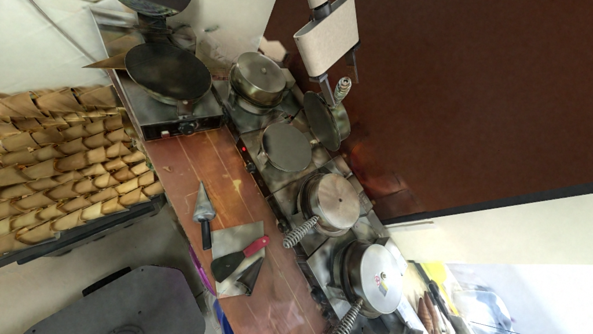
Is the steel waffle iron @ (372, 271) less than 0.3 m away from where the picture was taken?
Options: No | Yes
No
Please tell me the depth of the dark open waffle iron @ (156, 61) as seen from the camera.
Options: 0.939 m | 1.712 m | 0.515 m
0.515 m
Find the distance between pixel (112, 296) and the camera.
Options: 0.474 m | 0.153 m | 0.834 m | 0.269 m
0.834 m
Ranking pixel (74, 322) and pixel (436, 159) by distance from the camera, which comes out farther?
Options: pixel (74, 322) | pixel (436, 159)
pixel (74, 322)
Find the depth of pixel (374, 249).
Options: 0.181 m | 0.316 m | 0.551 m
0.551 m
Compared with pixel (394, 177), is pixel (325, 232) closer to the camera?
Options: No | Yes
Yes
